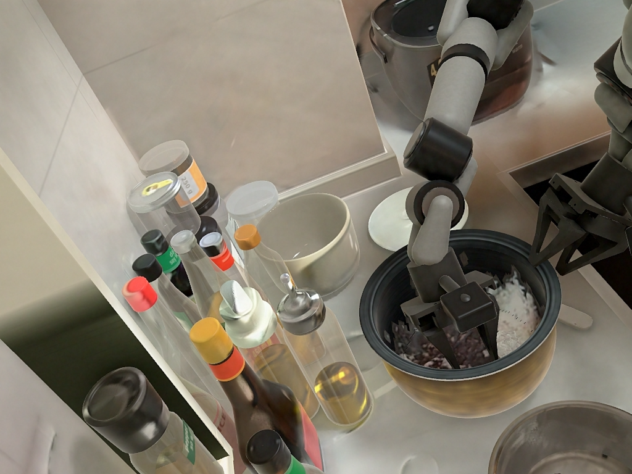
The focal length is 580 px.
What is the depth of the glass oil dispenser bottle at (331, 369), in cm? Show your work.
True size: about 6.4 cm
Edges: (307, 382), (354, 358)
Apparent size = sqrt((354 - 307)^2 + (382 - 358)^2) = 53 px
Depth = focal length * true size / apparent size = 580 * 6.4 / 53 = 70.0 cm
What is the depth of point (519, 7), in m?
0.770
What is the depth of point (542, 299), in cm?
72.9
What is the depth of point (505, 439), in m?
0.598
